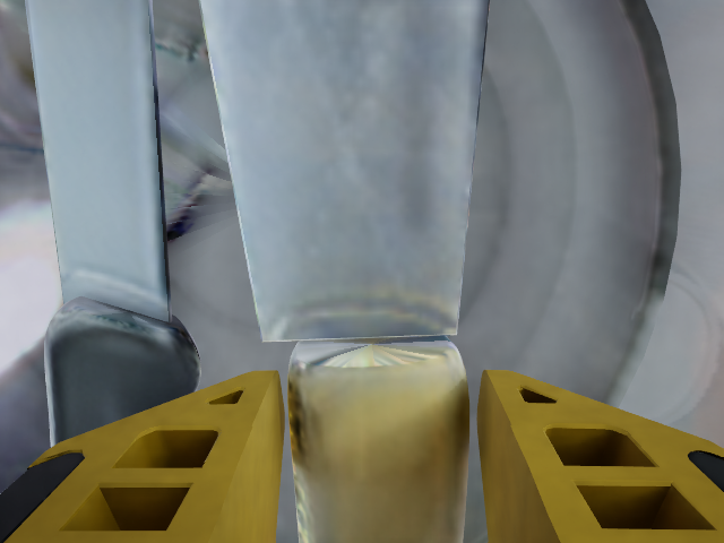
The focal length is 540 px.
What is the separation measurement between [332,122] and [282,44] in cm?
1.4

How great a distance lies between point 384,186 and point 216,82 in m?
0.030

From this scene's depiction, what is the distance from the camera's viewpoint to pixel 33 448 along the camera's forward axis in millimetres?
155

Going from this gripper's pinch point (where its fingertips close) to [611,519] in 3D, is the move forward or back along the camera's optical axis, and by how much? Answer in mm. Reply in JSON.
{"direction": "back", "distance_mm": 33}

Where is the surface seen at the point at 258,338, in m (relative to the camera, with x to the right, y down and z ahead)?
(-0.039, 0.026, 0.203)

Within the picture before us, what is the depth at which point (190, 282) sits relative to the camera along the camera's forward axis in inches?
7.86

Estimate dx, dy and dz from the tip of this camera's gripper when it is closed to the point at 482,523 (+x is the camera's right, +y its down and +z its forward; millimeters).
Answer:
(25, 38, 27)

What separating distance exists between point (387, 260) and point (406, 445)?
3.2 centimetres

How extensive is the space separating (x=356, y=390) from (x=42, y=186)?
0.468 feet

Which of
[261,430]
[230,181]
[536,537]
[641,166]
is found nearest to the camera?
[536,537]

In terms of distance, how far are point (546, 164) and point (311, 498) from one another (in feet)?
0.336

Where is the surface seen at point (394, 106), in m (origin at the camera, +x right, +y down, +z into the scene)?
(0.005, -0.026, 0.084)

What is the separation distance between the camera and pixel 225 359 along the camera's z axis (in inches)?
7.86

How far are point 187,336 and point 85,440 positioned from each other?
4.7cm

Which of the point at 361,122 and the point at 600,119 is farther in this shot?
the point at 600,119

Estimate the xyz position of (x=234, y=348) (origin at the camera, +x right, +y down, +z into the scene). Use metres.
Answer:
(-0.048, 0.029, 0.201)

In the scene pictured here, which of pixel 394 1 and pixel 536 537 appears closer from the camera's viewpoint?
pixel 536 537

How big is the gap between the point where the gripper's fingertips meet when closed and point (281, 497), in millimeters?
94

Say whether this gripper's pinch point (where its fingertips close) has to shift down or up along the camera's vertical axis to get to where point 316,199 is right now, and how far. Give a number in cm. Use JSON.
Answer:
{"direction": "up", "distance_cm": 3.2}

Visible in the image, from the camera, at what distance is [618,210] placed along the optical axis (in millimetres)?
114

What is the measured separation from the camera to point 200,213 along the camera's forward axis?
0.630ft

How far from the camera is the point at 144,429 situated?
0.072 metres

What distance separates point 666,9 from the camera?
168 millimetres

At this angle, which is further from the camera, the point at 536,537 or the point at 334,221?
the point at 334,221

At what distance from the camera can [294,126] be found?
0.084m

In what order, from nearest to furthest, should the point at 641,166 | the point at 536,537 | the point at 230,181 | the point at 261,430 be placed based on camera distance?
the point at 536,537 → the point at 261,430 → the point at 641,166 → the point at 230,181

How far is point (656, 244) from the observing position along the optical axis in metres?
0.101
